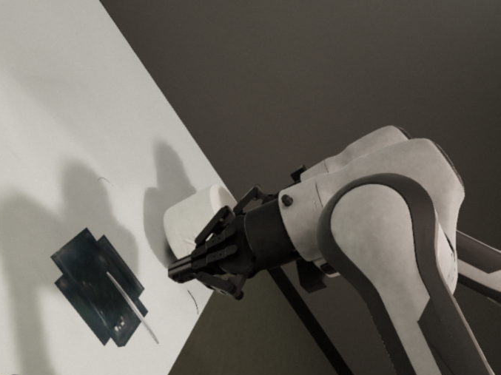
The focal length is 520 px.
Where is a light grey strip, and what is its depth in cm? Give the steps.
Location: (132, 303)
Edge pixels: (107, 271), (158, 341)
Size in pixels = √((158 − 107)² + (341 − 271)²) = 87 px
Physical size ≈ 13.0 cm
Distance from the camera = focal length × physical size ÷ size in pixels = 520 × 13.0 ÷ 87 = 77.7 cm
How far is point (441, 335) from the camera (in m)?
0.375
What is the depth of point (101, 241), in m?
0.795
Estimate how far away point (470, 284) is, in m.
0.699
